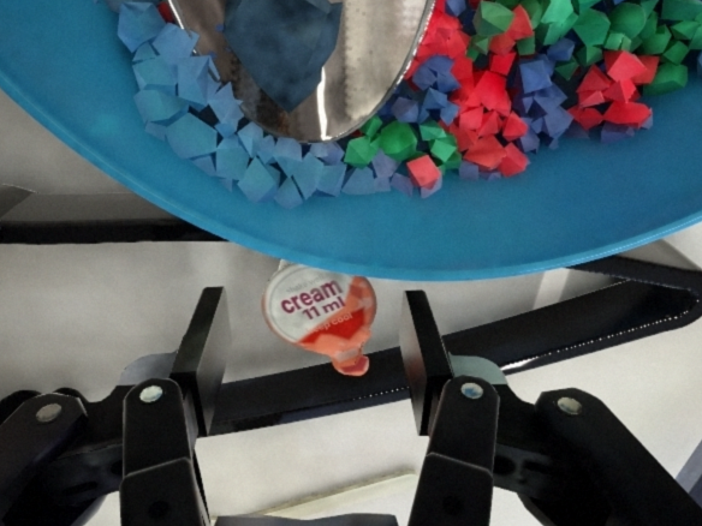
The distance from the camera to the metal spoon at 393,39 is 87 millimetres.
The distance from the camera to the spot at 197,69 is 82 millimetres.
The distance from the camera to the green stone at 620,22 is 89 millimetres.
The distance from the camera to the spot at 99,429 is 95 millimetres.
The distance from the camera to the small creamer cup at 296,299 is 141 millimetres.
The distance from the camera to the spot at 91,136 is 77 millimetres.
